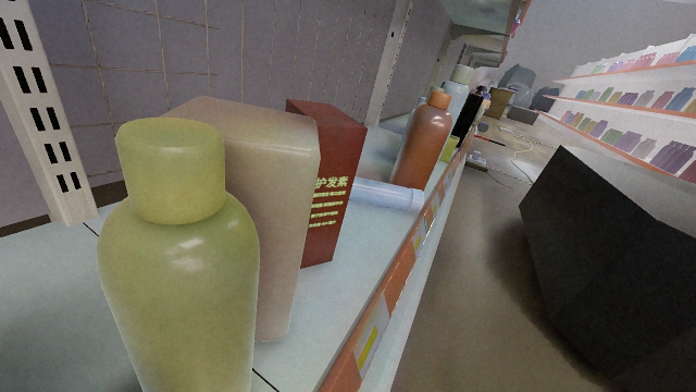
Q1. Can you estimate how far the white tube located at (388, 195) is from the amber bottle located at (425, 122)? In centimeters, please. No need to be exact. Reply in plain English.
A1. approx 15 cm

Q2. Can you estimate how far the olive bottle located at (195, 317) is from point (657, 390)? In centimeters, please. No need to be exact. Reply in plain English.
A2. approx 54 cm

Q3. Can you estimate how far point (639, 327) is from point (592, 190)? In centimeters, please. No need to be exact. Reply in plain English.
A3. approx 24 cm

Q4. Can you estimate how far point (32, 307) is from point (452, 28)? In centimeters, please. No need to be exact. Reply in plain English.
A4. approx 192 cm

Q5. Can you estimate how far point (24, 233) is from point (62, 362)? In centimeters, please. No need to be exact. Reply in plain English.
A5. approx 17 cm

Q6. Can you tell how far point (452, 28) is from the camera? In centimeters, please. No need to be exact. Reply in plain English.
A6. Somewhere near 150 cm.

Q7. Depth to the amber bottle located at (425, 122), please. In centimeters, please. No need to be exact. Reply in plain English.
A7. I'd say 45 cm.

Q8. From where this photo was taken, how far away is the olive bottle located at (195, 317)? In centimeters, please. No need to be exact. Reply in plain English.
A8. The camera is 9 cm from the olive bottle located at (195, 317).

